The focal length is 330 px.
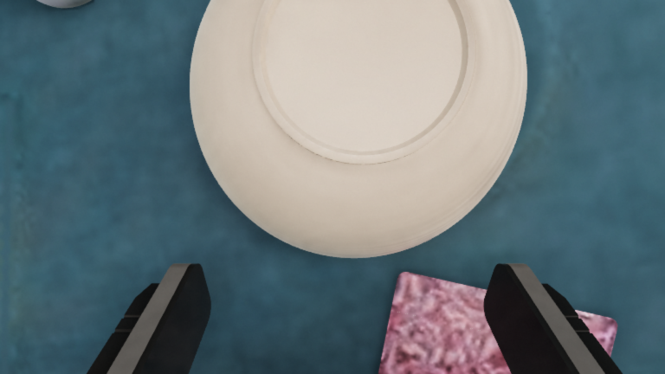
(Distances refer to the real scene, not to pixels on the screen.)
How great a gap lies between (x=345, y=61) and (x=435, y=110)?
23 mm

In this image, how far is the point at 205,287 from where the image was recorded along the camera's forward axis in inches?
3.92

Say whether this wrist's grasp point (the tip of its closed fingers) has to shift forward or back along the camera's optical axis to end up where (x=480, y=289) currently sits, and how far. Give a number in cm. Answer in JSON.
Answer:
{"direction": "forward", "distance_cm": 2.3}

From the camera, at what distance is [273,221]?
3.63 inches

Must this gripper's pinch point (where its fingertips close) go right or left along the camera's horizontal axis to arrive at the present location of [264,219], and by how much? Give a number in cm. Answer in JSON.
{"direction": "left", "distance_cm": 2.4}

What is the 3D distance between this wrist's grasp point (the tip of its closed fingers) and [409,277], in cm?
3.5

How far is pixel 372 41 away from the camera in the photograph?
0.242 ft

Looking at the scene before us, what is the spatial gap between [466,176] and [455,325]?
7.4 cm

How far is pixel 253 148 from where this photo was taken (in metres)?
0.079

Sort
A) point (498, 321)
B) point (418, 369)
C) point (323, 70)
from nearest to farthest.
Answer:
point (323, 70) < point (498, 321) < point (418, 369)

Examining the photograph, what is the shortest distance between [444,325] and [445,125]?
0.089 m

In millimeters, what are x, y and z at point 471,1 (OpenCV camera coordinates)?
(32, -42, 75)

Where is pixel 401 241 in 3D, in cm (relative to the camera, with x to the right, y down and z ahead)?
(1.9, 1.5, 9.3)

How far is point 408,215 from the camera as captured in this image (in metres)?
0.083

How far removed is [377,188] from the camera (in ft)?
0.254

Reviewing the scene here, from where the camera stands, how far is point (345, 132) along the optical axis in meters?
0.074

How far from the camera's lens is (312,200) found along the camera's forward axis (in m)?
0.081

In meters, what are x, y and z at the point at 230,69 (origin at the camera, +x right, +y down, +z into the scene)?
(-0.024, -0.028, 0.078)

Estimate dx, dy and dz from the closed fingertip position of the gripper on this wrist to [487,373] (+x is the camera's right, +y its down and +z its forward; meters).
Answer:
(0.055, 0.046, 0.023)

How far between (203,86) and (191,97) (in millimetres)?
11

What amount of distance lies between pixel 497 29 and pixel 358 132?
0.136 feet

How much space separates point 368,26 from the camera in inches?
2.90

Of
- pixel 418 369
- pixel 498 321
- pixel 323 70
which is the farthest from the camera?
pixel 418 369

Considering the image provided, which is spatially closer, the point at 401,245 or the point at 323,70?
the point at 323,70

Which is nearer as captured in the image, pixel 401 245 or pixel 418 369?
pixel 401 245
